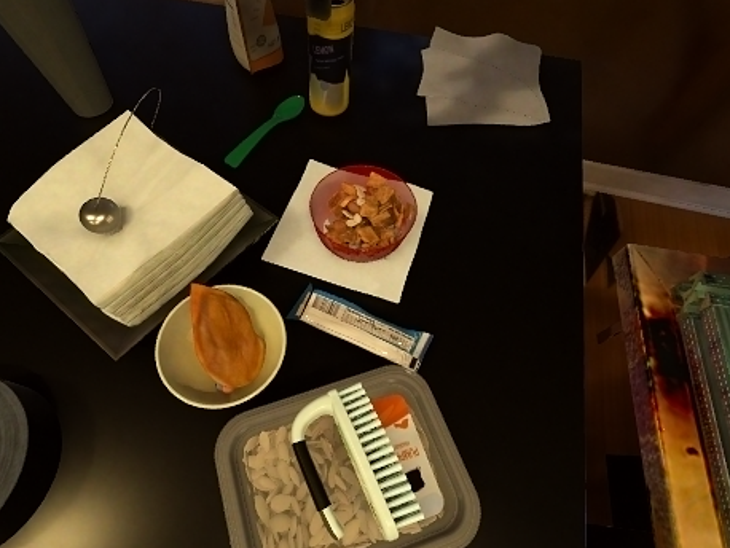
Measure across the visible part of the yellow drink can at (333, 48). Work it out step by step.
Real span ≈ 5.4 cm
Edge pixels: (307, 47), (352, 50)
Apparent span = sqrt((352 - 307)^2 + (50 - 47)^2) = 45 px
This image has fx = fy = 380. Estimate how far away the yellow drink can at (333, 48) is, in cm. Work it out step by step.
Depth = focal length * real span / apparent span = 380 * 5.4 / 45 = 45.6 cm
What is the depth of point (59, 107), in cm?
55.5
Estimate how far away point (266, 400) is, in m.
0.373
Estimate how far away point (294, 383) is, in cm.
38.0
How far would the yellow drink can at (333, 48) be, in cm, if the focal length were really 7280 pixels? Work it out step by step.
Depth = focal length * real span / apparent span = 7280 * 5.4 / 45 = 873.6 cm
